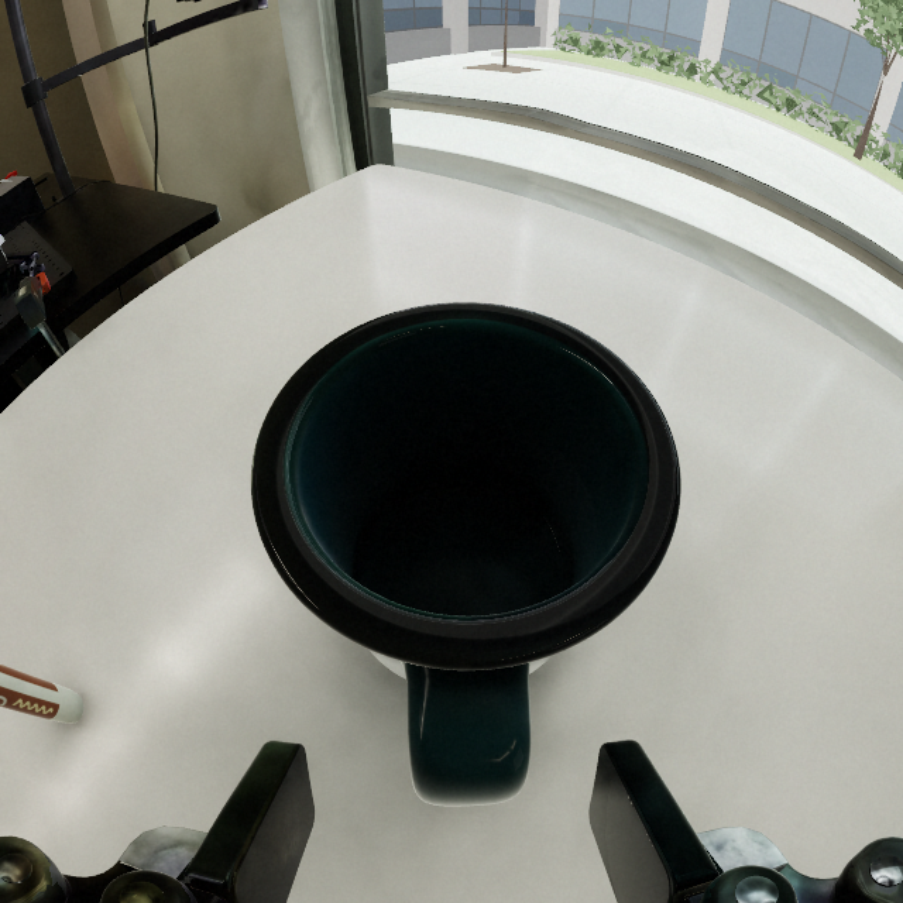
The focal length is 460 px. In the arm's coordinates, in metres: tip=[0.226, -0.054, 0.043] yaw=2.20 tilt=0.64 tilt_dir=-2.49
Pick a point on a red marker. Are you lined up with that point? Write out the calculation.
Red marker: at (44, 694)
Spot straight below the gripper: (452, 774)
Gap right in the image ≈ -0.166 m
Gap up in the image ≈ -0.005 m, ignoring height (the point only appears above the landing spot because of the viewpoint)
Image right, in the arm's axes = (cos(yaw), sin(yaw)) = (cos(2.20), sin(2.20)) = (-0.589, 0.808)
Image up, in the arm's axes = (-sin(yaw), cos(yaw)) = (-0.808, -0.589)
Move = gap right × image right + gap up × image up = -0.166 × (-0.589, 0.808) + (-0.005) × (-0.808, -0.589) = (0.102, -0.131) m
New position = tip + move = (0.226, -0.054) + (0.102, -0.131) = (0.328, -0.185) m
Length of the move = √(0.102² + (-0.131)²) = 0.166 m
Lined up (within 0.02 m)? 0.166 ≥ 0.02, so no
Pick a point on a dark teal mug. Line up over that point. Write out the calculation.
Dark teal mug: at (407, 428)
Spot straight below the gripper: (452, 774)
Gap right in the image ≈ -0.017 m
Gap up in the image ≈ 0.109 m
Image right, in the arm's axes = (cos(yaw), sin(yaw)) = (cos(2.20), sin(2.20)) = (-0.589, 0.808)
Image up, in the arm's axes = (-sin(yaw), cos(yaw)) = (-0.808, -0.589)
Move = gap right × image right + gap up × image up = -0.017 × (-0.589, 0.808) + 0.109 × (-0.808, -0.589) = (-0.078, -0.078) m
New position = tip + move = (0.226, -0.054) + (-0.078, -0.078) = (0.148, -0.132) m
Length of the move = √((-0.078)² + (-0.078)²) = 0.110 m
Lined up before the move (within 0.02 m)? 0.110 ≥ 0.02, so no
